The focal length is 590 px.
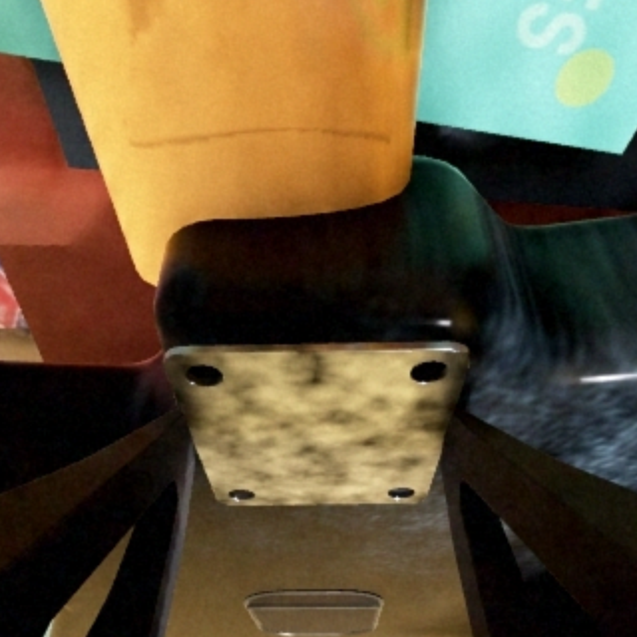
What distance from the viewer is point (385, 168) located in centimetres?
9.8

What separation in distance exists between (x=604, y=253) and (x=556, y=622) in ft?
0.818

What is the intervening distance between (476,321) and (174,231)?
0.054m

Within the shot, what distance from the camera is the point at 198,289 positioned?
0.305ft

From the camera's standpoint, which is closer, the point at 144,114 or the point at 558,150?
the point at 144,114

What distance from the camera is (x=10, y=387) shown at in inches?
6.20

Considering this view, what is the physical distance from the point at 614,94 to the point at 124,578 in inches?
4.93

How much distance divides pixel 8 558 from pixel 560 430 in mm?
103

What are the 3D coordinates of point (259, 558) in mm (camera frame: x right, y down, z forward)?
(-19, 77, 183)

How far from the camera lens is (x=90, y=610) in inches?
9.21

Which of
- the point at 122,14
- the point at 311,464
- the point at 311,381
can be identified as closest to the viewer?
the point at 122,14

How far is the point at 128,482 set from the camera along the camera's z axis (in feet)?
0.257

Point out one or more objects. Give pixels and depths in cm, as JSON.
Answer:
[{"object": "metal neck plate", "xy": [351, 415], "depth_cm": 10.9}]

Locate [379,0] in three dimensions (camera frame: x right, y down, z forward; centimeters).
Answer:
(0.8, -4.0, 7.8)

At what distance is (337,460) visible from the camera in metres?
0.124

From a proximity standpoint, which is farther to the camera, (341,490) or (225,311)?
(341,490)

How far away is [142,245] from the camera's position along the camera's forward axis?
0.109m

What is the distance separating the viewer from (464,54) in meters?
0.111
